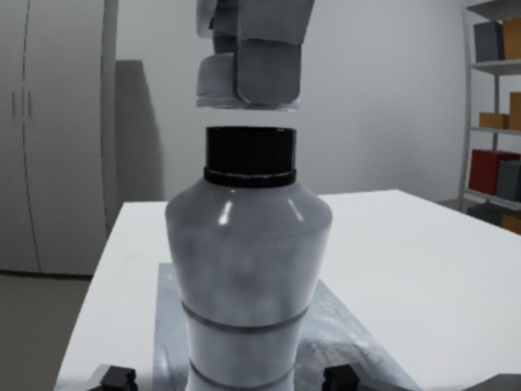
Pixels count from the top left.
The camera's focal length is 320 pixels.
- Tell me how far into the scene pixel x=273, y=383 sits, measured from the camera.
Options: 47 millimetres | 115 millimetres | 74 millimetres
- 115 millimetres
- Euclidean distance, fingertips → pixel x=171, y=376?
Options: 43 millimetres | 27 millimetres | 71 millimetres | 116 millimetres
- 116 millimetres
- Give the lateral move that would center the gripper on pixel x=273, y=383.
- right by 19 millimetres
- Along the approach vector, what's the offset from the TCP to pixel x=349, y=329?
Options: 92 millimetres | 141 millimetres
- 141 millimetres
- My fingers vs pixel x=349, y=329: how far apart, left to right?
Options: left by 111 millimetres | right by 111 millimetres
- right by 111 millimetres
